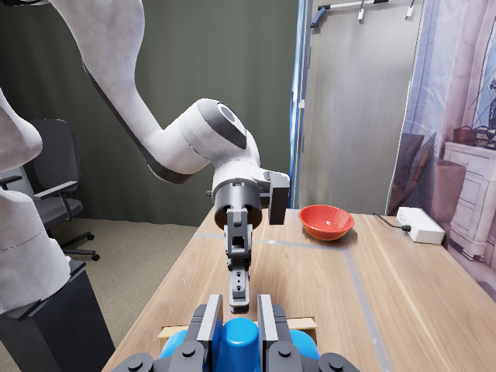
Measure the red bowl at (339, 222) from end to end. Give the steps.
Physical size ~ 15.6 cm
Opposite edges: (301, 222), (354, 222)
Size in pixels = 354 - 301 = 53 px
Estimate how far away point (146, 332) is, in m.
0.449
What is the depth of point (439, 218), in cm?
69.6
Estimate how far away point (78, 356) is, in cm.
60.7
